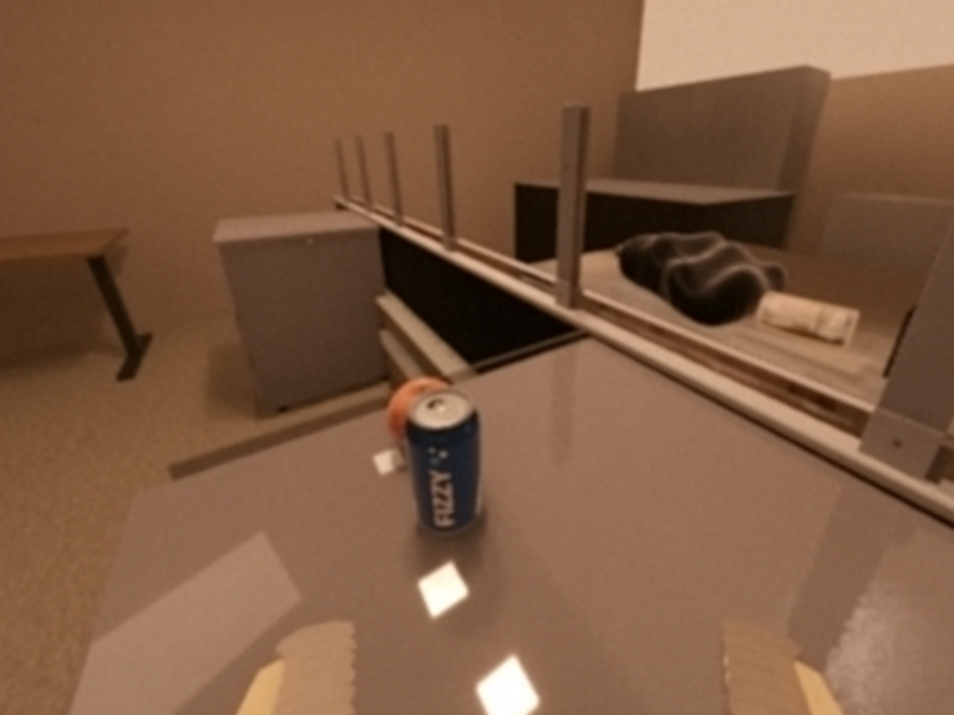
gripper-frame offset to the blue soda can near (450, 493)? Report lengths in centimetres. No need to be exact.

Go 7 cm left, 4 cm down and 19 cm forward.

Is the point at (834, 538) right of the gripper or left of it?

Right, no doubt.

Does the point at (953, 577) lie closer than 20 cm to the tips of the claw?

Nope.

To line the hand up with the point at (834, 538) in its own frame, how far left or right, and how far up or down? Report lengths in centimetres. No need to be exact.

The in-plane displacement from the gripper axis to the point at (834, 538) amounts to 27 cm right and 9 cm down.

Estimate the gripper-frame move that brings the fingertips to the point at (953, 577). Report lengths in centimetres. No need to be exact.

The TCP reaches the point at (953, 577) after a tool-frame translation of 35 cm right, 11 cm down and 19 cm forward.

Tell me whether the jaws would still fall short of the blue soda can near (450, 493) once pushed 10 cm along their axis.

Yep.

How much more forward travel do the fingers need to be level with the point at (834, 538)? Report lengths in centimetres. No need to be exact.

Roughly 22 cm ahead of the tips.

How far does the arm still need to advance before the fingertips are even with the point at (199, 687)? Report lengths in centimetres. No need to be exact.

12 cm more.

